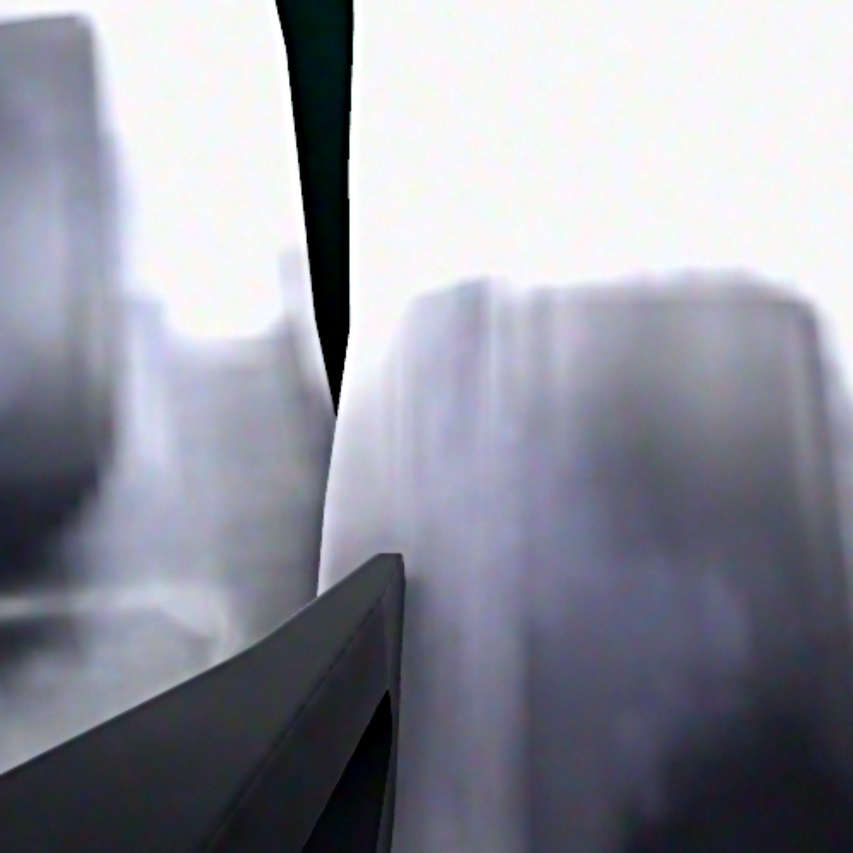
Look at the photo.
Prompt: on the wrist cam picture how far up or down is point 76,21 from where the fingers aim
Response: 2.0 inches up.

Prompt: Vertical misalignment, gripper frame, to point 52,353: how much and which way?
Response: 0.9 inches up in the tool frame.

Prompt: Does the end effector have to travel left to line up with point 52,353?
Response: Yes

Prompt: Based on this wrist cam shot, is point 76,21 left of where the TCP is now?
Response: Yes

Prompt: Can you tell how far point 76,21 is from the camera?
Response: Looks like 5.5 inches.

